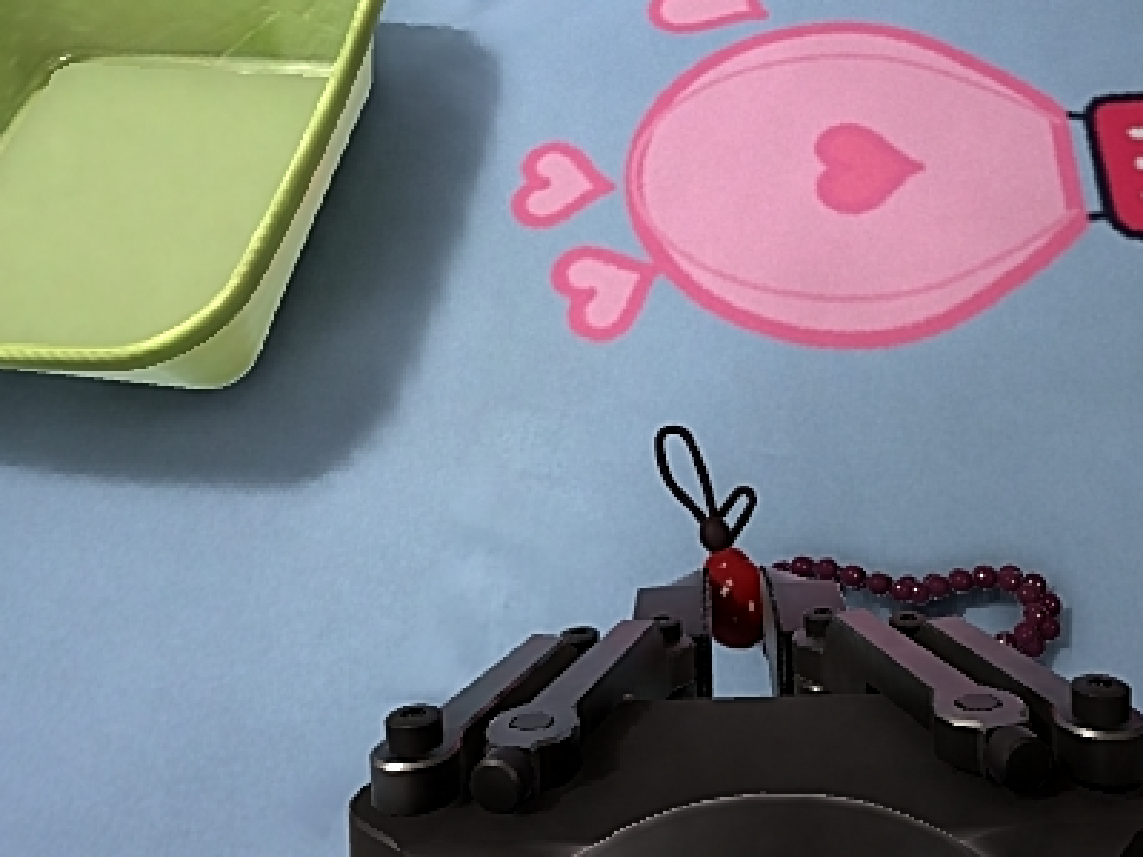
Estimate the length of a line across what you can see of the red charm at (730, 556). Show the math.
Real span ≈ 4.7 cm
Edges: (693, 437), (758, 642)
Span in the image = √((758 - 693)² + (642 - 437)²) = 215 px
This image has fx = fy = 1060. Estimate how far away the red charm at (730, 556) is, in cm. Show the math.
Distance from the camera = focal length × real span / span in the image = 1060 × 4.7 / 215 = 23.2 cm
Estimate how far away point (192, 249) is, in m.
0.37
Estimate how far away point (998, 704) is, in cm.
12.3
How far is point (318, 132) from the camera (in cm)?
31.8
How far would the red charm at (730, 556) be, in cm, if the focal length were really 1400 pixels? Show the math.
Distance from the camera = focal length × real span / span in the image = 1400 × 4.7 / 215 = 30.6 cm
